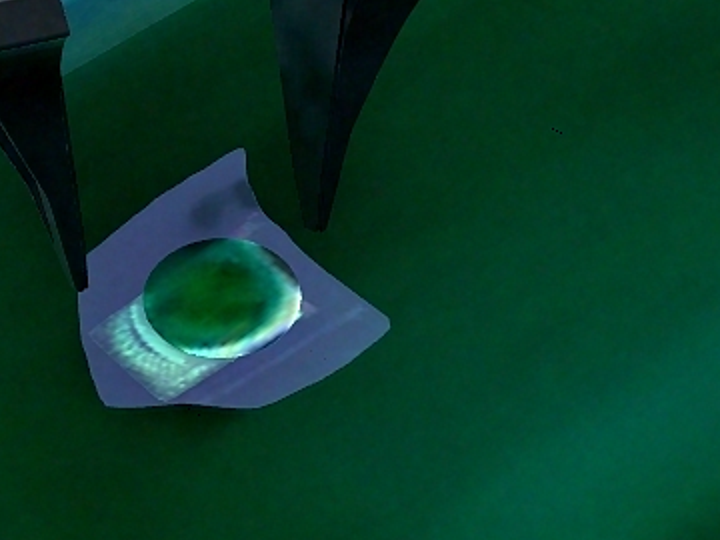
Query: Say the depth of the small zip bag at (253,333).
Result: Roughly 51.0 cm
Query: Compute the depth of point (621,195) in camera coordinates.
Result: Roughly 57.2 cm
Query: What distance is point (513,459) from the camera at?
Result: Roughly 51.7 cm
